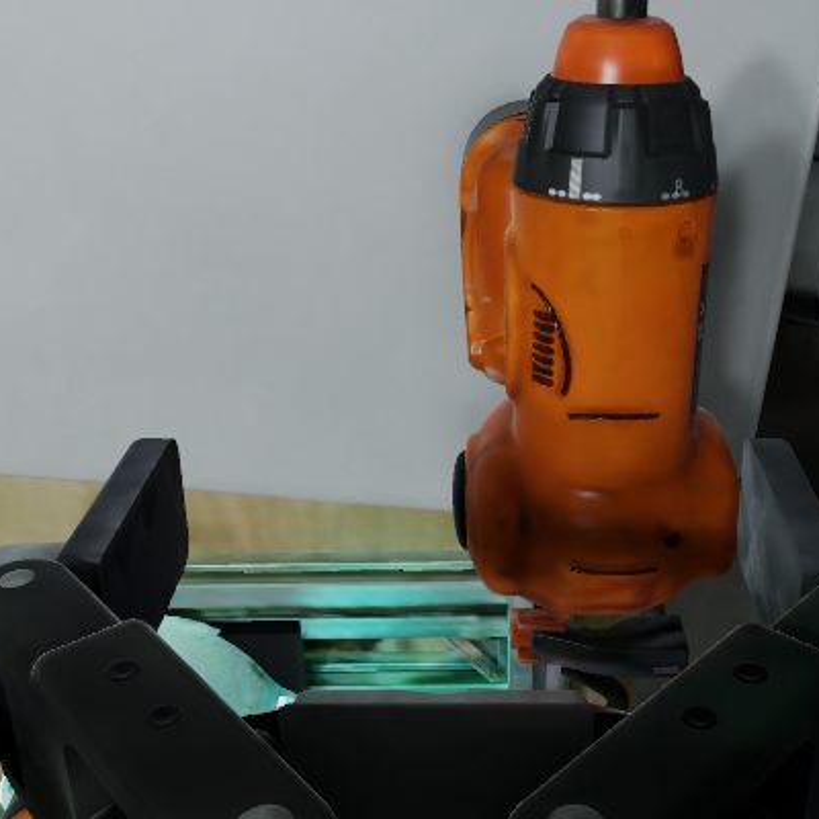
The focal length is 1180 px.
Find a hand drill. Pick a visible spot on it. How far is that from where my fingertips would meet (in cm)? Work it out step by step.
Where the fingertips would meet: pixel (464, 455), depth ≈ 19.4 cm
Hand drill: pixel (594, 531), depth ≈ 29.7 cm
Forward = object depth - fingertip depth = 29.7 - 19.4 = 10.3 cm
Right of the fingertips ≈ 2.9 cm
Down from the fingertips ≈ 2.3 cm
Straight-line distance = √(forward² + right² + down²) = √(10.3² + 2.9² + 2.3²) = 10.9 cm
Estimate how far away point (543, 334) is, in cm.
28.9
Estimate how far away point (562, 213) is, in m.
0.273
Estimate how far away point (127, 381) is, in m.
0.548
